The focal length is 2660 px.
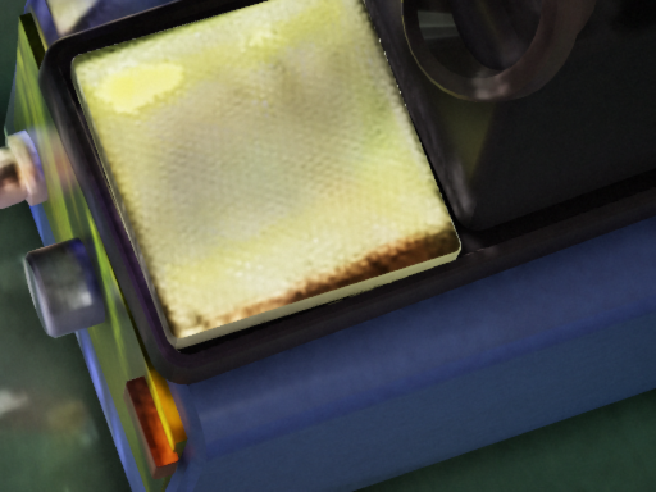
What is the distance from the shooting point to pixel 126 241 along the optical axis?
23.67 inches

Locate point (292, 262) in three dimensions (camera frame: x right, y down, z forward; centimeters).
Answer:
(-0.8, 0.4, 59.9)

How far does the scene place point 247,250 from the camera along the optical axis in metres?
0.599

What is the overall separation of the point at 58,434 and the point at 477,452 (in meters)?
0.112

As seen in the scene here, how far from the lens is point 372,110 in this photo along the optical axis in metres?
0.614

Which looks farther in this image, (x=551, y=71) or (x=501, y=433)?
(x=501, y=433)

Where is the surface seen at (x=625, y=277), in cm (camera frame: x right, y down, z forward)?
(7.0, 0.7, 62.7)

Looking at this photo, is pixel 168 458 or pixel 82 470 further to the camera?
pixel 82 470

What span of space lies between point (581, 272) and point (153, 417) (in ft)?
0.347

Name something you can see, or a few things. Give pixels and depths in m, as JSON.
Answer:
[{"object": "yellow sponge", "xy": [259, 150], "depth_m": 0.607}]

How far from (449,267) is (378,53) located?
0.053 m

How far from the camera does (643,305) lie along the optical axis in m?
0.630

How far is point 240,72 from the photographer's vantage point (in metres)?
0.613

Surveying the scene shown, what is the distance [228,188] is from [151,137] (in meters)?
0.021

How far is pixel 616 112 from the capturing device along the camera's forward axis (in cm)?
59.9

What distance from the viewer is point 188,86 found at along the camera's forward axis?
610 millimetres

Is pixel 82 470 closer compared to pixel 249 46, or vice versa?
pixel 249 46

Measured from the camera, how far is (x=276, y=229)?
1.972ft
